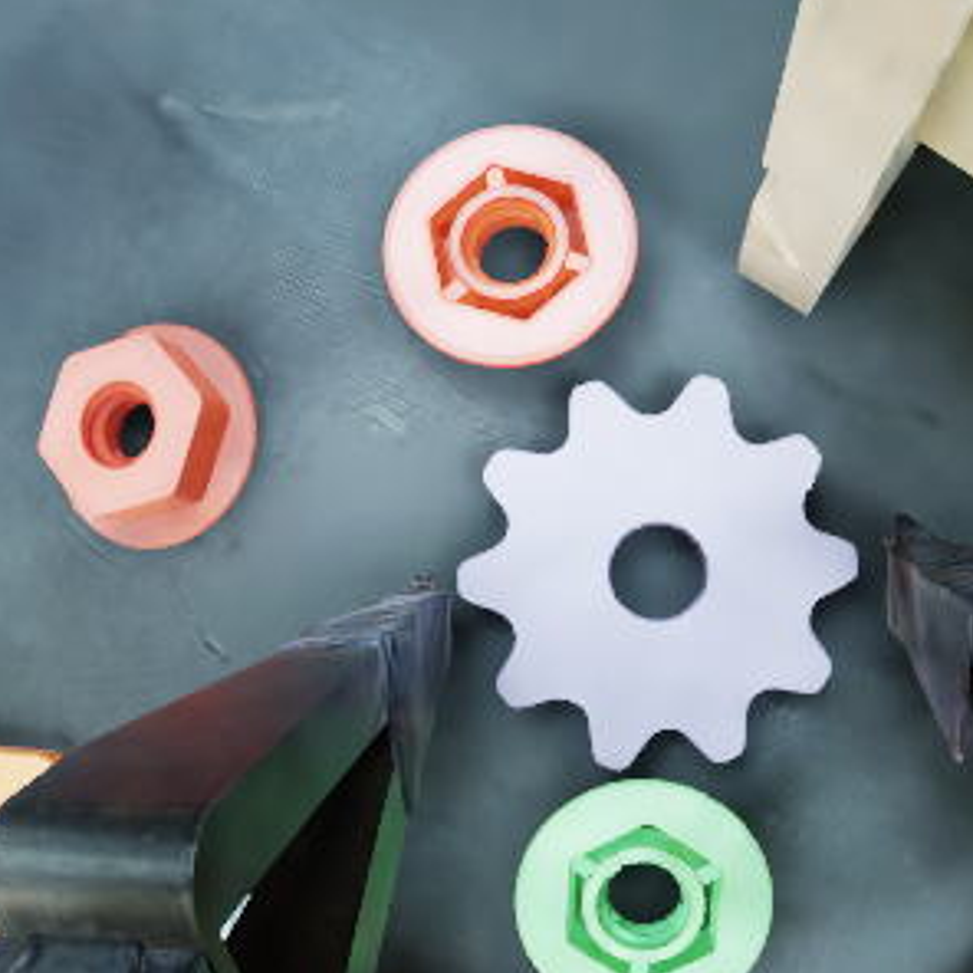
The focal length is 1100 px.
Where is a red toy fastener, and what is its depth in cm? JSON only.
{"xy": [142, 359], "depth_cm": 14.3}
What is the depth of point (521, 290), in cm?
14.3
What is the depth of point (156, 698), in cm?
15.6
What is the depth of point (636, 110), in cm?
15.6
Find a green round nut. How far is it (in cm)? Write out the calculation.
Location: (708, 856)
Edges: (516, 900), (771, 900)
Size in the image = 771 - 516 = 255 px
Real size: about 3.4 cm
Depth = focal length * real size / size in the image = 1100 * 3.4 / 255 = 14.7 cm
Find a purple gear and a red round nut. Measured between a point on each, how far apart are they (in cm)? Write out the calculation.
Purple gear: at (563, 521), depth: about 14.6 cm
Red round nut: at (481, 169), depth: about 14.3 cm
Difference in the image plane: about 5.0 cm
Depth difference = 14.6 - 14.3 = 0.3 cm
Straight-line distance = sqrt(difference in the image plane^2 + depth difference^2) = sqrt(5.0^2 + 0.3^2) = 5.0 cm
